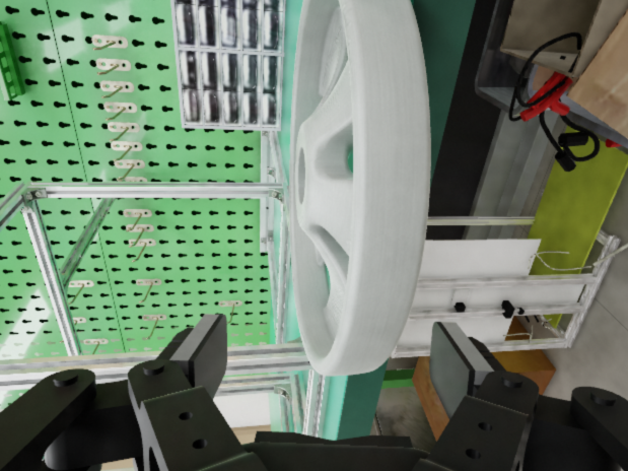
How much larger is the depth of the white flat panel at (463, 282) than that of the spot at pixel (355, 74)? 842 mm
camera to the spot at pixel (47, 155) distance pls 1109 mm
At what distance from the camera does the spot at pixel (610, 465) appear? 95 mm
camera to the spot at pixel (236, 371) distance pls 418 mm
